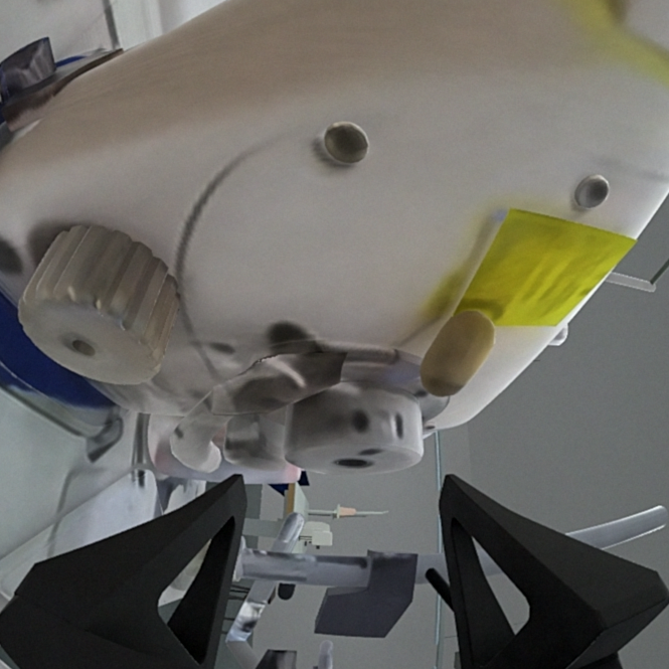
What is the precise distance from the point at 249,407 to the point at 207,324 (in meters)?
0.033

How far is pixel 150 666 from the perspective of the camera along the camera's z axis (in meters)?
0.026

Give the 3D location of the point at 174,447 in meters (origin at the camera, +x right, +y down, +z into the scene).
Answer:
(-0.074, 0.052, 0.144)

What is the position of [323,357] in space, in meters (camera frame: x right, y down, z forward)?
(-0.003, 0.006, 0.087)

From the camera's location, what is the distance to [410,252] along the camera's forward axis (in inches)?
2.81

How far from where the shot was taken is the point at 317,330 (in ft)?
0.326

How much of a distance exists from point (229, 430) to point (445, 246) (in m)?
0.132

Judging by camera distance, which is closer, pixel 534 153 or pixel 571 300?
pixel 534 153

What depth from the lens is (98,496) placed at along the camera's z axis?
6.38 inches

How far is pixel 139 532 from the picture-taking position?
5.7cm

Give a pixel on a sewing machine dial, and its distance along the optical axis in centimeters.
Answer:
(69, 307), 5.7 centimeters

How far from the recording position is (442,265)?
0.074 m

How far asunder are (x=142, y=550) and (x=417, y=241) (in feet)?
0.272

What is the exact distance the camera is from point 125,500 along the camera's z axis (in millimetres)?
180

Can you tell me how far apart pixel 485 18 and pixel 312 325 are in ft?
0.272

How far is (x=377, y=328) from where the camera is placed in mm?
96

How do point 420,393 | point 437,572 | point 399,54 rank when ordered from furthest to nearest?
point 437,572 → point 420,393 → point 399,54

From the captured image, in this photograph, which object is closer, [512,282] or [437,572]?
[512,282]
